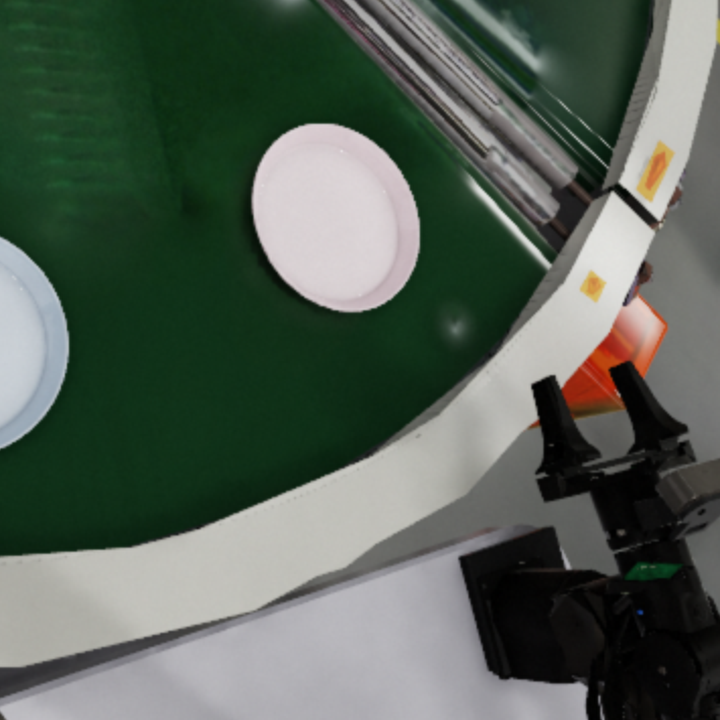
At what distance from the camera does the pale pink plate at (339, 197) appear? Approx. 107.2 centimetres
I'd like to know the width of the pale pink plate at (339, 197). Approx. 17.9 centimetres
